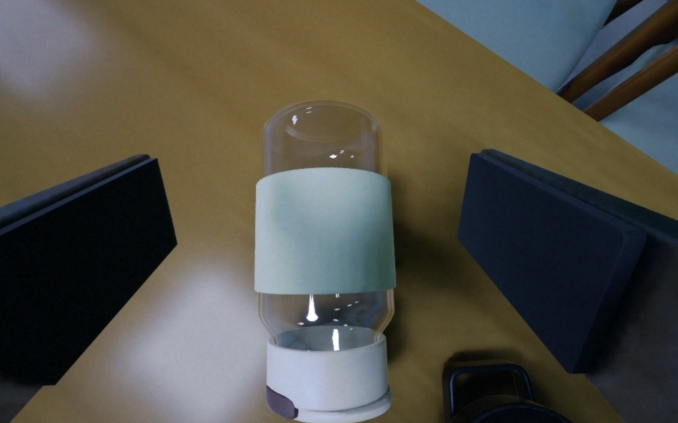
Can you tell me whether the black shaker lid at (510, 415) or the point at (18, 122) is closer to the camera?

black shaker lid at (510, 415)

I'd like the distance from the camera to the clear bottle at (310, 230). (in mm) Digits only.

148

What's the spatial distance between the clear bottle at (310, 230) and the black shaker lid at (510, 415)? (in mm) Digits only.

167

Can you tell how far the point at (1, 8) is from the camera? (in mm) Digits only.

250

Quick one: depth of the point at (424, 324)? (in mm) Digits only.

220

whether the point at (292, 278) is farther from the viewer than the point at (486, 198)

Yes.

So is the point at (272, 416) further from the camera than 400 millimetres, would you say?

No.

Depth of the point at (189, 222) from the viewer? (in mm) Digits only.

226

